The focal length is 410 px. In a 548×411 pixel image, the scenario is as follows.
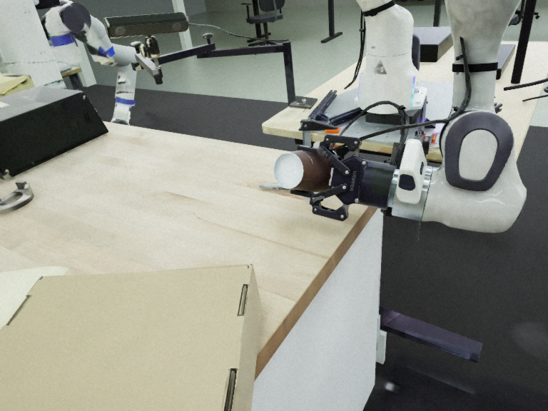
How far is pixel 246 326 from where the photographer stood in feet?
1.584

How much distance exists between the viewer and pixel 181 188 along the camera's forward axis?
0.943 meters

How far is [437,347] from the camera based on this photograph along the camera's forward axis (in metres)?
1.317

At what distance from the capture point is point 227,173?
3.212ft

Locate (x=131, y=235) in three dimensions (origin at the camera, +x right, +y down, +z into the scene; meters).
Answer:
(-0.276, 0.059, 0.798)

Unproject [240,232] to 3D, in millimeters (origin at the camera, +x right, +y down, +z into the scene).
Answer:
(-62, 51, 766)

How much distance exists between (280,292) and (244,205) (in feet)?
0.893

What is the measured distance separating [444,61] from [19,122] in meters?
1.434

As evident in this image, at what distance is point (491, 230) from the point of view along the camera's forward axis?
0.608m

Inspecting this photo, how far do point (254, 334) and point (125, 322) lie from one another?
0.156 m

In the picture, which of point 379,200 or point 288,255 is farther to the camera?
point 288,255

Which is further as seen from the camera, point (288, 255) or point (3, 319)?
point (288, 255)

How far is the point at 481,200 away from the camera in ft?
1.933

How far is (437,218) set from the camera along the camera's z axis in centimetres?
63.1

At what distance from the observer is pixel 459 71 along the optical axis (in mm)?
660

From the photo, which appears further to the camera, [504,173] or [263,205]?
[263,205]

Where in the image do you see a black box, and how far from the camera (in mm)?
(47, 125), 1138 mm

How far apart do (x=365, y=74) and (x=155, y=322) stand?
0.846m
